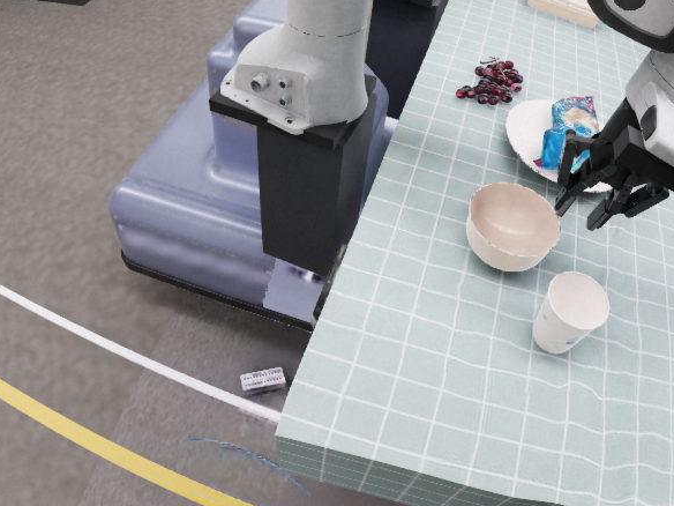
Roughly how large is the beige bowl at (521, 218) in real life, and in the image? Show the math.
Physical size ≈ 11.6 cm
Edge pixels: (475, 191), (542, 258)
Size in the image = √((542 - 475)² + (258 - 191)²) = 95 px
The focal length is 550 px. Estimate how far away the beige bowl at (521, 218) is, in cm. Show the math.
Depth = focal length · physical size / size in the image = 550 · 11.6 / 95 = 67.2 cm
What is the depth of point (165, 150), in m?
1.21
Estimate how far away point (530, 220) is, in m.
0.69
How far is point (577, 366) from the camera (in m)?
0.59
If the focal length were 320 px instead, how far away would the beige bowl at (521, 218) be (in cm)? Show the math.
Depth = focal length · physical size / size in the image = 320 · 11.6 / 95 = 39.1 cm
